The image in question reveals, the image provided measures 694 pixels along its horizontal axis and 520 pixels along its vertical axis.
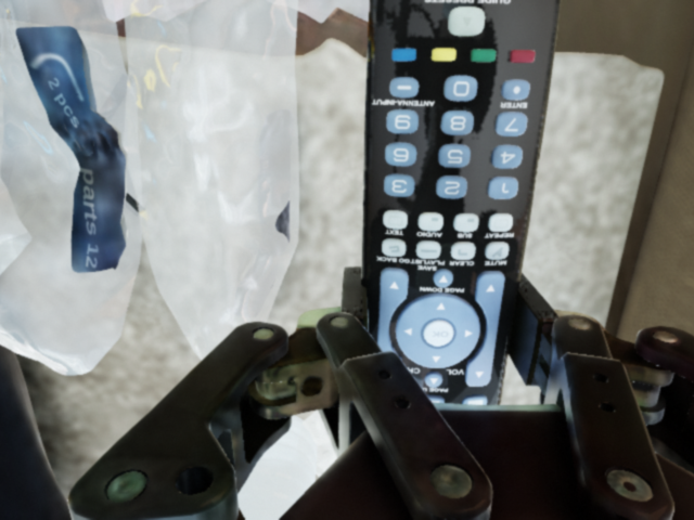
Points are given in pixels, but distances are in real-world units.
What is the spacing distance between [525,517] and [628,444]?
0.021 meters

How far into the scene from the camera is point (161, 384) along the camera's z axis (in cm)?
32.7

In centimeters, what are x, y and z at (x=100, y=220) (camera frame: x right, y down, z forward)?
(-11.6, -1.9, 23.3)

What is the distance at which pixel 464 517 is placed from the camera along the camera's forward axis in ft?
0.217

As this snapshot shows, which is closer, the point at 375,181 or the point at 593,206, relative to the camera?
the point at 375,181

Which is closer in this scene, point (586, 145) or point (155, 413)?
point (155, 413)

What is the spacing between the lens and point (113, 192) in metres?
0.232

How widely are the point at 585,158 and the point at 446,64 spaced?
0.187 m

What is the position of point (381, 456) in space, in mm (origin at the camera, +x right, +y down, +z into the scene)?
(6, 33, 84)

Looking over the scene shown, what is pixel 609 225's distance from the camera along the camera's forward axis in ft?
0.954

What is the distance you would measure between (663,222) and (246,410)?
0.254m

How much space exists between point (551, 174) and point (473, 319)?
16.7 centimetres

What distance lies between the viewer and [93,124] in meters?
0.220

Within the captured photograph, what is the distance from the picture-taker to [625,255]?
0.499 m

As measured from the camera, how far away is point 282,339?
115 mm

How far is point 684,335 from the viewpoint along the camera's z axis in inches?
4.65

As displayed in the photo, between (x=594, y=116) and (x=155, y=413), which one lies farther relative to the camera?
(x=594, y=116)
